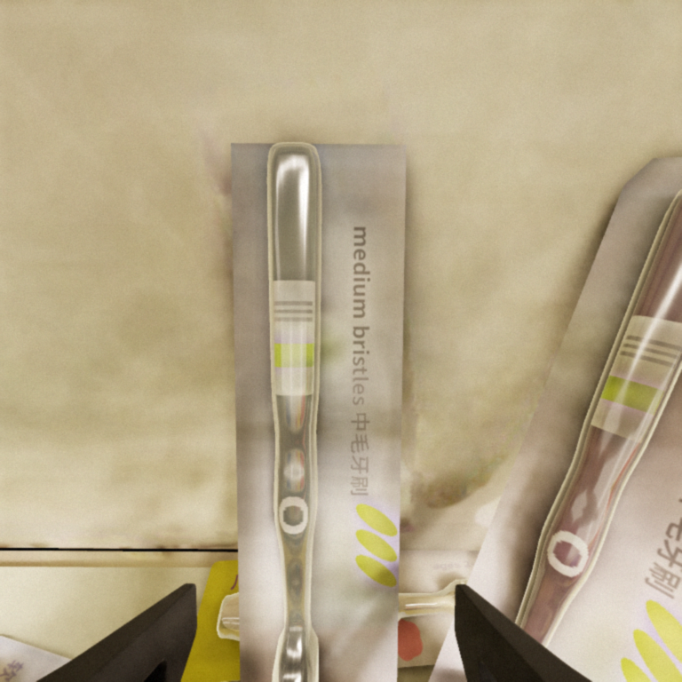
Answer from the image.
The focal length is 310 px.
The fingertips would draw even with the point at x=248, y=475 after a forward move of 22 mm.
The fingertips would draw even with the point at x=189, y=421 after a forward move of 65 mm.
The fingertips would draw even with the point at x=164, y=588 after a forward move of 86 mm.
In the left-right direction, the point at x=189, y=421 is displaced from the claw by 67 mm left.
Pointing the fingers straight at the point at x=248, y=475 calls for a shift of 27 mm left and 25 mm up.
The point at x=164, y=588 lies to the gripper's left.
The end-effector-frame vertical offset from the gripper line to the point at x=189, y=421 comes out to 30 mm up.
